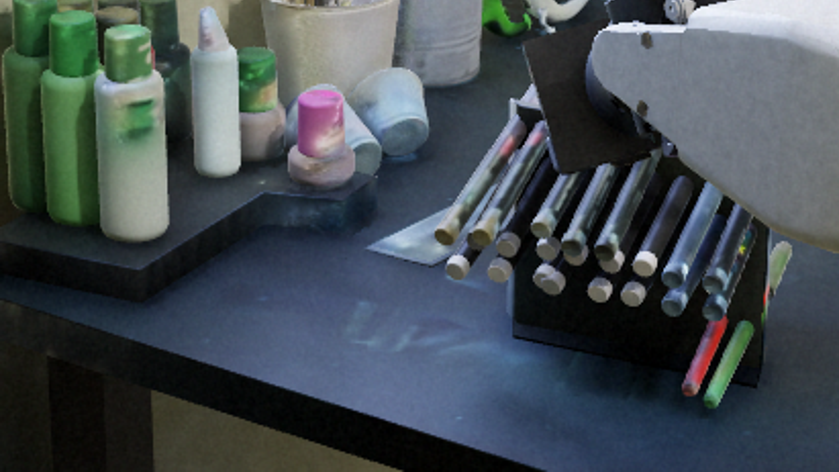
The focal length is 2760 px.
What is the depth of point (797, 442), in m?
1.35
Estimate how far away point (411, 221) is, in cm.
157.7
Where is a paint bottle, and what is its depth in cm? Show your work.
Location: (323, 146)
Opposite edges: (321, 90), (321, 185)
Span in the image = 185 - 90 = 95 px
Actual span ~ 5.4 cm
Depth = focal length * actual span / span in the image = 2760 * 5.4 / 95 = 156.9 cm
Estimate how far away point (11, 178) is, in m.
1.52
